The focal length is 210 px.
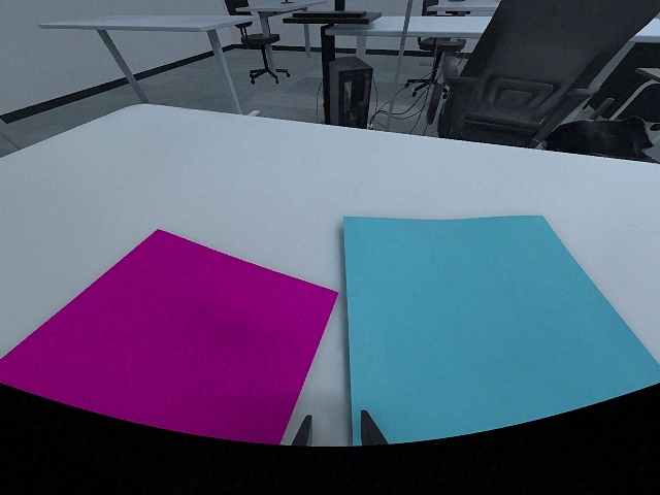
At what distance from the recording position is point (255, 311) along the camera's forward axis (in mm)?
172

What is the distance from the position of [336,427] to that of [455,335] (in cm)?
10.4

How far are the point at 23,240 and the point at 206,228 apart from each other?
0.655 ft

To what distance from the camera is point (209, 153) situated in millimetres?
341

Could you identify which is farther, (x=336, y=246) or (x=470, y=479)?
(x=336, y=246)

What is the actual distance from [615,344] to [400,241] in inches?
6.56

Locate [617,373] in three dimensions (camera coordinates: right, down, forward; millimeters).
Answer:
(194, 86, 141)

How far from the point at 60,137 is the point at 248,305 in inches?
21.62

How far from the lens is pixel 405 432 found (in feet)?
0.41

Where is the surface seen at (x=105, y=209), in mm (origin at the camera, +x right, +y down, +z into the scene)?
(-279, -47, 259)

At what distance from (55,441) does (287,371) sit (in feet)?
0.50

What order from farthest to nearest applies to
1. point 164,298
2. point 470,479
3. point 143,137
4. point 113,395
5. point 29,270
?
point 143,137
point 29,270
point 164,298
point 113,395
point 470,479

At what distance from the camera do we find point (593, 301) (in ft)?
0.56

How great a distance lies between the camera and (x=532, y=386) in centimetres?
13.7

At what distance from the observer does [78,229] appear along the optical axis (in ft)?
0.78

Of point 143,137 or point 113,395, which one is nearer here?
point 113,395

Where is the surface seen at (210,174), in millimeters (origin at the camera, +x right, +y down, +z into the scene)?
(-173, -106, 302)

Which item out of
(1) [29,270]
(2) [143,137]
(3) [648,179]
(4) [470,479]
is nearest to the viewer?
(4) [470,479]

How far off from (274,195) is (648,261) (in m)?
0.39

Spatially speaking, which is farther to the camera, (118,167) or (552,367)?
(118,167)

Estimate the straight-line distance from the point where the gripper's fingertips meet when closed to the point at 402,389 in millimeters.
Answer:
50

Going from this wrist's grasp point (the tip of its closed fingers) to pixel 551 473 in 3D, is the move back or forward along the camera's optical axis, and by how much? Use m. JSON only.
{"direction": "back", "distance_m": 0.097}

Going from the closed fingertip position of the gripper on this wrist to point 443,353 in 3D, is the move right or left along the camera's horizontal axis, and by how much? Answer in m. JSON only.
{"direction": "right", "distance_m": 0.078}

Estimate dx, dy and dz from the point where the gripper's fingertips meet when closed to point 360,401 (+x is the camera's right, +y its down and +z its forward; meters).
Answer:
(0.016, 0.002, 0.018)

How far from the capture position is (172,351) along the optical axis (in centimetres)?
15.5

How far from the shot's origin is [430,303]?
170mm

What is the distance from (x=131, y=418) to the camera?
132 mm
